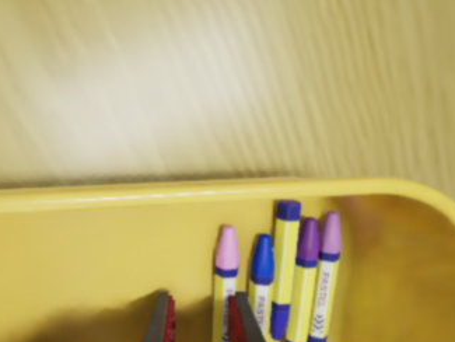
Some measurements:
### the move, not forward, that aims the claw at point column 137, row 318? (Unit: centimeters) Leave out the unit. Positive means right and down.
-3.2, 0.5

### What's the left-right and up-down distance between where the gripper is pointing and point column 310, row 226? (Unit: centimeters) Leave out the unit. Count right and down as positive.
5.2, -4.2

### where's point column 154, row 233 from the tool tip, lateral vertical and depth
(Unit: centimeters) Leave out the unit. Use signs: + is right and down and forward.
-2.2, -4.0, 0.8

